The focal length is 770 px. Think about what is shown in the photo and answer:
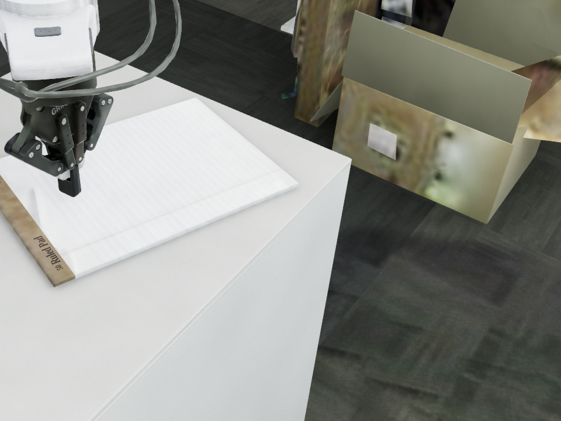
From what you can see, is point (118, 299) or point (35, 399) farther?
point (118, 299)

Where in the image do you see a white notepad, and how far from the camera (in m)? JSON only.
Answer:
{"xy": [131, 171], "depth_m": 0.873}

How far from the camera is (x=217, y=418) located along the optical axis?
2.949 ft

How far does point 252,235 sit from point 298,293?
0.18 metres

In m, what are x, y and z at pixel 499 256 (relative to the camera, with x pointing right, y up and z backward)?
(0.687, -0.144, -2.421)

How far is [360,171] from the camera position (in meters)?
2.70

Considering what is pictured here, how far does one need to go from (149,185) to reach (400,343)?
1.40 m

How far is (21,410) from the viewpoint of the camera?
62.6 centimetres

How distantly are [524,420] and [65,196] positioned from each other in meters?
1.51

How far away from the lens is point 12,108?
3.150 ft

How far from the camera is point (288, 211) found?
2.792ft

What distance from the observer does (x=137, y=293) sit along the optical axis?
0.74 meters

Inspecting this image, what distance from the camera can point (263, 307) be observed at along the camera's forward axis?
2.882 ft

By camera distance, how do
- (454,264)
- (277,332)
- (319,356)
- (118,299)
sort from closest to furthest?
(118,299), (277,332), (319,356), (454,264)

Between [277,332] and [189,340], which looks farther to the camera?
[277,332]

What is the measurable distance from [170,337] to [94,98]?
0.25m

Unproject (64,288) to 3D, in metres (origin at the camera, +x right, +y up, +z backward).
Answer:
(-0.208, -0.075, -0.734)

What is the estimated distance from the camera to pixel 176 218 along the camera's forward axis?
817mm
